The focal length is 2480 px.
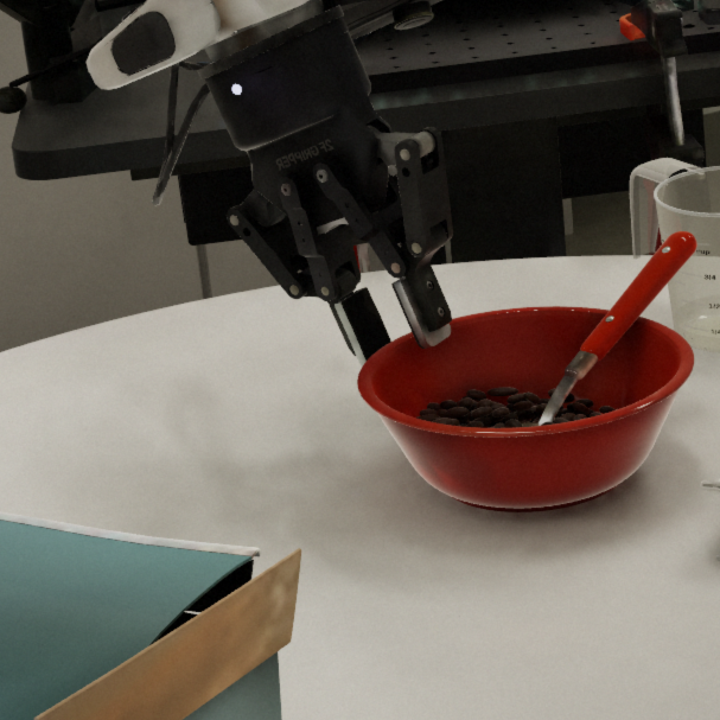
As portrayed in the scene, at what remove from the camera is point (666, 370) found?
1218mm

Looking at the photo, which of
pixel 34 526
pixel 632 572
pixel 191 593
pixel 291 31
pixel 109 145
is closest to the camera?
pixel 191 593

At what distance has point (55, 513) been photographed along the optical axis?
1.236m

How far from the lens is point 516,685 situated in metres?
1.032

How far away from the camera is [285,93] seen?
119.8 cm

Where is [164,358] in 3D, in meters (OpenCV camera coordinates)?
(-0.112, -0.001, 1.416)

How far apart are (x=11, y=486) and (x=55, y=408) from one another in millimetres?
100

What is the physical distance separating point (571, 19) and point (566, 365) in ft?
1.472

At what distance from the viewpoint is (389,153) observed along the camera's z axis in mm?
1204

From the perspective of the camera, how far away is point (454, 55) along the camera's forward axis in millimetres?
1597

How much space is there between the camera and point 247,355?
1.408 metres

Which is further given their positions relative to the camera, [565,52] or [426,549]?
[565,52]

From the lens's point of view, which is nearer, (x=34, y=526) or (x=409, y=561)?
(x=34, y=526)

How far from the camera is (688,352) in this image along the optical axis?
3.930ft

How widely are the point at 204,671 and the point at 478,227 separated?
0.952 meters

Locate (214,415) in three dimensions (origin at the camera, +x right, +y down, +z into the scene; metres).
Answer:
(-0.078, 0.030, 1.331)

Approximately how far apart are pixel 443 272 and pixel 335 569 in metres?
0.392
